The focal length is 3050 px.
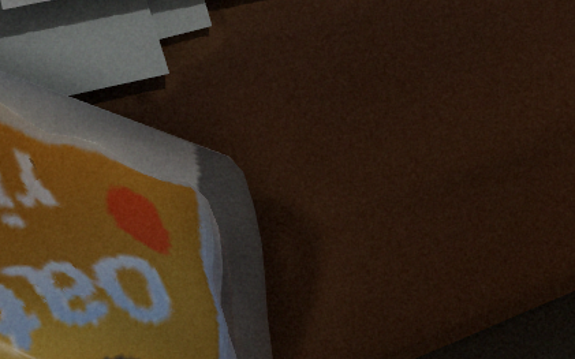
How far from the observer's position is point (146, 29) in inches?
27.58

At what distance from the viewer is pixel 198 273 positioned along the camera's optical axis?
25.18 inches

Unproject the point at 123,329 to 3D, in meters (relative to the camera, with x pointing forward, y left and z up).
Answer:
(0.612, 0.033, -0.030)

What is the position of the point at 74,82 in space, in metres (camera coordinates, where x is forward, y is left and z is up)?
(0.698, 0.049, 0.022)

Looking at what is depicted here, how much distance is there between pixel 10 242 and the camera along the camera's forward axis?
24.50 inches

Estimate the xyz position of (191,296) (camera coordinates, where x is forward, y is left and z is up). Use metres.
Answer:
(0.632, 0.020, -0.024)

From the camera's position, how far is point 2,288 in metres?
0.611

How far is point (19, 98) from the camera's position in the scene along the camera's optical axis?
2.222 ft

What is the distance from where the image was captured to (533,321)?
28.51 inches

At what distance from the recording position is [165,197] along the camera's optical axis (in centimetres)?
65.3

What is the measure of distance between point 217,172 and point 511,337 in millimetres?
82

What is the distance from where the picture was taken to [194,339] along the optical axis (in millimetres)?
621

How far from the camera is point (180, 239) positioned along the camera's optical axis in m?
0.646

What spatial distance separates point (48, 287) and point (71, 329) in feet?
0.037
